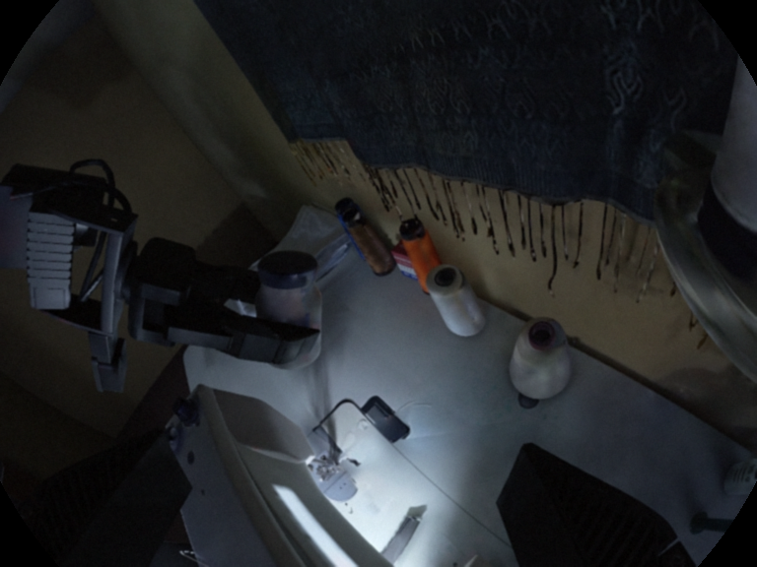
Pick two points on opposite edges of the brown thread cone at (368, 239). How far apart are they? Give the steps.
Real size ~ 13.4 cm
Edge pixels: (350, 208), (389, 274)
Apparent size = sqrt((389 - 350)**2 + (274 - 208)**2) = 77 px
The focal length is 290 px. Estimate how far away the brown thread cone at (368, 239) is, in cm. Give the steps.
Distance from the camera = focal length * real size / apparent size = 290 * 13.4 / 77 = 50.5 cm
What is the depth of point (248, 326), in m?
0.208
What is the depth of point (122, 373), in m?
0.203
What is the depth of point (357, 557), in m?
0.132
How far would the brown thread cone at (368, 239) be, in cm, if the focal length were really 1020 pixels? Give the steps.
Distance from the camera = focal length * real size / apparent size = 1020 * 13.4 / 77 = 177.5 cm
